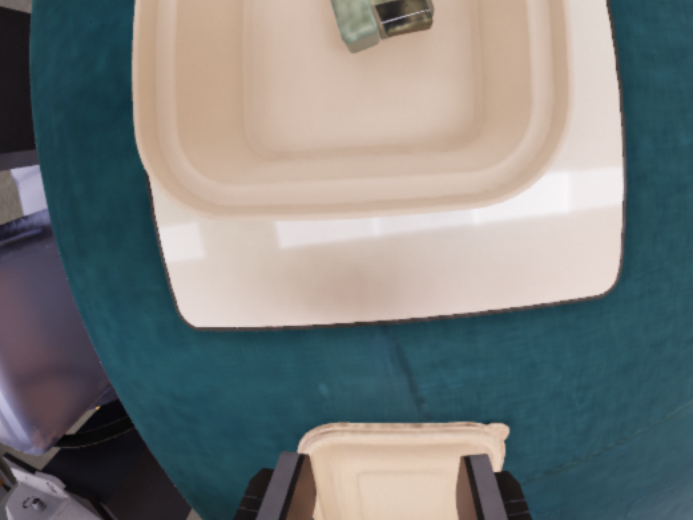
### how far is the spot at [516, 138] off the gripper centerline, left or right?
38mm to the right

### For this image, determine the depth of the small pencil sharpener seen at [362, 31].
approximately 114mm

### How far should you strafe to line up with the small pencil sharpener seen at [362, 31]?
8mm to the left

